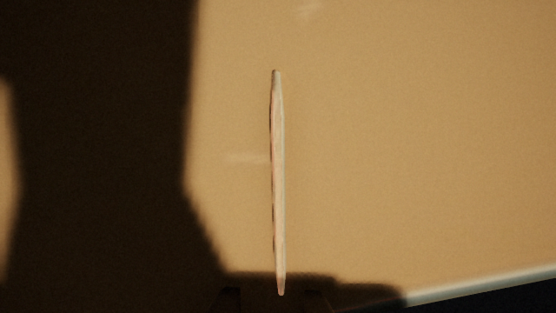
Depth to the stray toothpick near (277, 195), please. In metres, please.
Roughly 0.090 metres
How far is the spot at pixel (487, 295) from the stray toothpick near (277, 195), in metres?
Roughly 0.251 metres
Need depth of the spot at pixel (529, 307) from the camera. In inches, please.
Roughly 12.2 inches
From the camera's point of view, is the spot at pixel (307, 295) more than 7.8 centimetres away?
Yes
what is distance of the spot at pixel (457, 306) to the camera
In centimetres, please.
Roughly 31.0 centimetres
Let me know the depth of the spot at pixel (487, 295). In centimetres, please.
Roughly 30.5 centimetres
